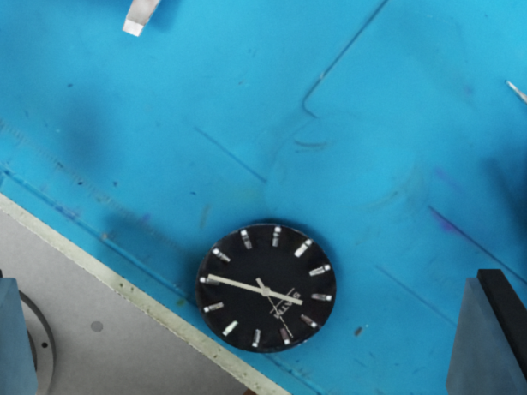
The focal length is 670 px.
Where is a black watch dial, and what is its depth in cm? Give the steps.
Pixel: (247, 272)
Opposite edges: (217, 240), (313, 336)
Span in the image = √((313 - 217)² + (336 - 240)²) = 136 px
Actual span ≈ 3.4 cm
Distance = focal length × actual span / span in the image = 670 × 3.4 / 136 = 16.8 cm
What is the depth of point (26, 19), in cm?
14.7
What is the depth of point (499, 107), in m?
0.152
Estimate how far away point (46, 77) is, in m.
0.150
